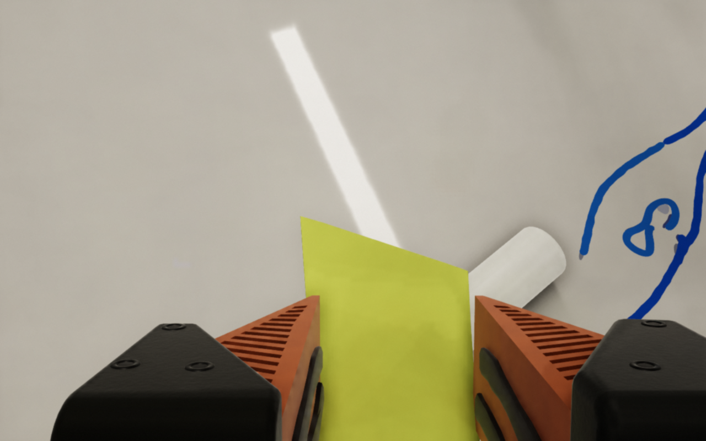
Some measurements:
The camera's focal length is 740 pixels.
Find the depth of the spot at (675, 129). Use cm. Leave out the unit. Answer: 25.6
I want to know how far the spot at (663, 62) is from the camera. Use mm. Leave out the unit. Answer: 270
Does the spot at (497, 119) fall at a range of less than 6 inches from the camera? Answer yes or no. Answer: No.
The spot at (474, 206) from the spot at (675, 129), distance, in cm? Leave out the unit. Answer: 7.9
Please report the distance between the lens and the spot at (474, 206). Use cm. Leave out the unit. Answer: 24.1
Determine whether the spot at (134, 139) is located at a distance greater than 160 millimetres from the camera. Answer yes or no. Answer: Yes.
